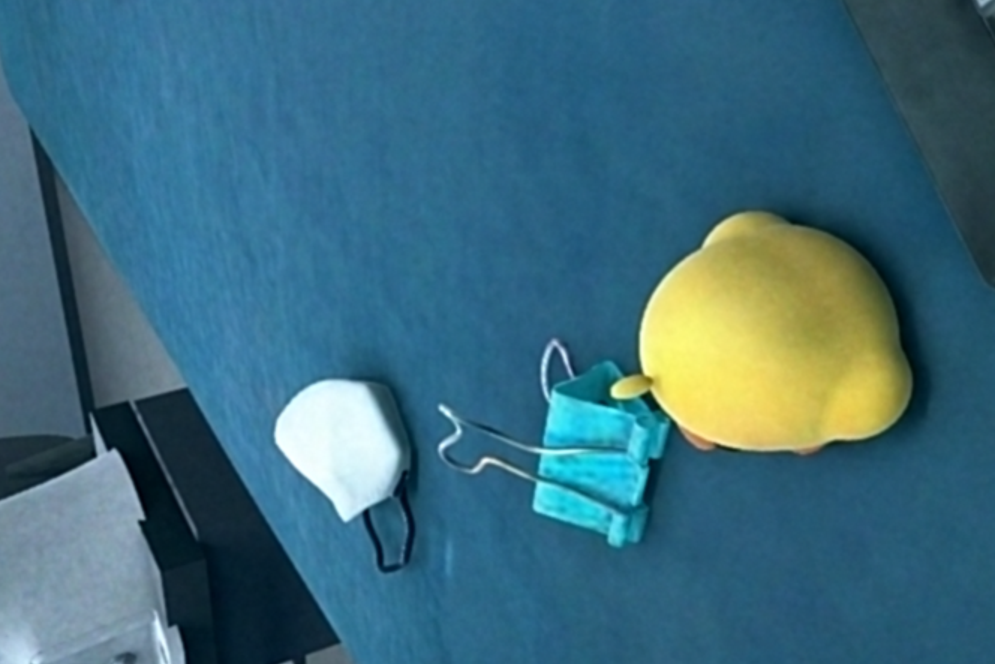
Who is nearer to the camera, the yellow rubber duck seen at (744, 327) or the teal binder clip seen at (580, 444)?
the yellow rubber duck
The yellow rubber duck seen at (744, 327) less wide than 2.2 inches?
yes
